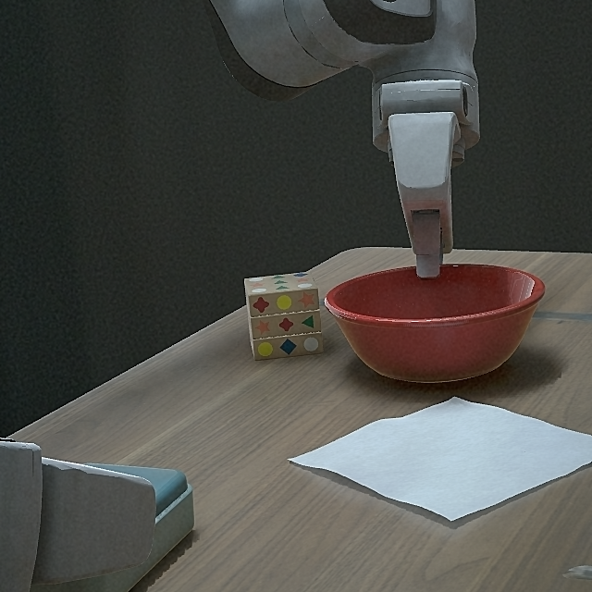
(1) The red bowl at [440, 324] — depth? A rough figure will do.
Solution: 0.93 m
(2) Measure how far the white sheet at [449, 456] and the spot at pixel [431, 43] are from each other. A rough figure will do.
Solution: 0.38 m
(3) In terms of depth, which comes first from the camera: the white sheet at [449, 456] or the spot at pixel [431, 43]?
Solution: The white sheet at [449, 456]
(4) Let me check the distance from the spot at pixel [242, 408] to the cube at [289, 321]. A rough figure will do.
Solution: 0.12 m
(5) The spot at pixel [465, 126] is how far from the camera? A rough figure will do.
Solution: 1.07 m
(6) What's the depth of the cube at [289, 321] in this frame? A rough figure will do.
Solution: 1.06 m
